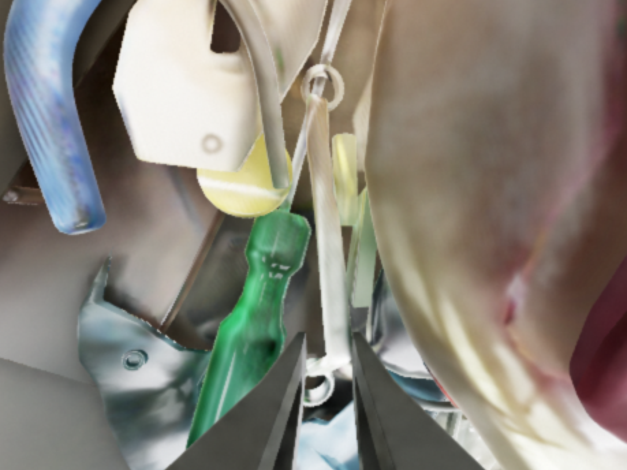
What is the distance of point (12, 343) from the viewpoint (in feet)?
0.352

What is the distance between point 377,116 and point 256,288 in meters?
0.075

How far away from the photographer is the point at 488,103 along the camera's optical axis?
59 millimetres

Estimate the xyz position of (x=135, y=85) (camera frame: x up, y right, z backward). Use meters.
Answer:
(0.050, -0.057, -0.090)

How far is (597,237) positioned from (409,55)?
0.228 feet

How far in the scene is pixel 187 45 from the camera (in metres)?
0.091

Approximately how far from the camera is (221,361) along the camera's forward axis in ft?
0.335

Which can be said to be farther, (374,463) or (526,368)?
(374,463)

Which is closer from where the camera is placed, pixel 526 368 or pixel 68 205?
pixel 526 368

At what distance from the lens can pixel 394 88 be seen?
0.080 m

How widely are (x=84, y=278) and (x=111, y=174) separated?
0.133ft

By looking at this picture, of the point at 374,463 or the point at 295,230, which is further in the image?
the point at 295,230

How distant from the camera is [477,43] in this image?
2.47 inches

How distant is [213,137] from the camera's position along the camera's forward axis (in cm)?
9.1

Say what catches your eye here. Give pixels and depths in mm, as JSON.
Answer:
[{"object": "steel ring spanner", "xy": [320, 149], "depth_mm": 99}, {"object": "blue handled pliers", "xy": [51, 150], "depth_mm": 78}]

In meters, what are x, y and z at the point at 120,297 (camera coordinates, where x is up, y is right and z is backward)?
(-0.023, -0.073, -0.110)

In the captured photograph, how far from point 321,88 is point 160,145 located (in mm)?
66

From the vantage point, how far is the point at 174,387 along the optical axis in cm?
11.9
